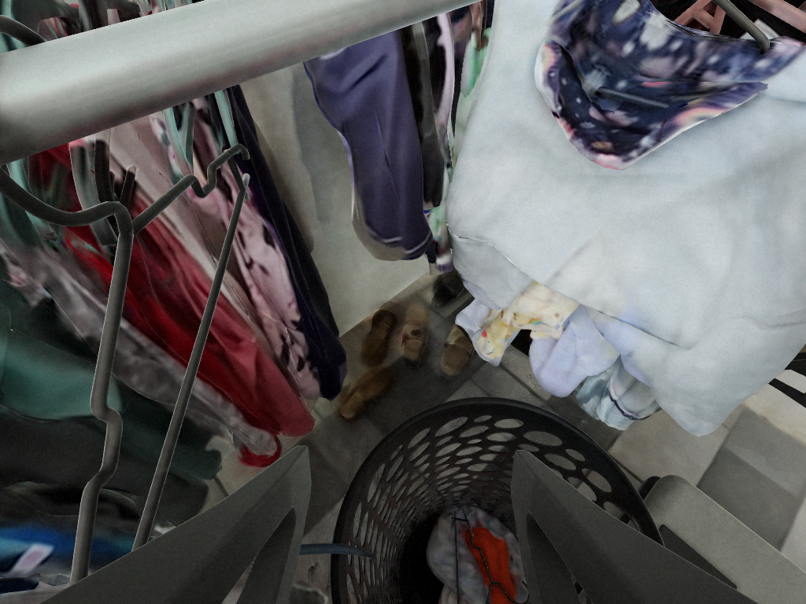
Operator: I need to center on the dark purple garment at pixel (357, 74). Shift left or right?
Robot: Left.
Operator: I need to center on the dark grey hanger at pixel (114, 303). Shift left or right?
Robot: Left.
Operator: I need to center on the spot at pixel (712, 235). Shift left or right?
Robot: Right.
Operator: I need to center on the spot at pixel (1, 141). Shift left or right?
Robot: Left.
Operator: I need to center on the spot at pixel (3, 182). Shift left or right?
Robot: Left.
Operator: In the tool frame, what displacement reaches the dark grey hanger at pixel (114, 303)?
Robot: 0.110 m to the left; 0.024 m up; 0.055 m forward.
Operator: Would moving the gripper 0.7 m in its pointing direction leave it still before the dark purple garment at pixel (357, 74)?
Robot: No.
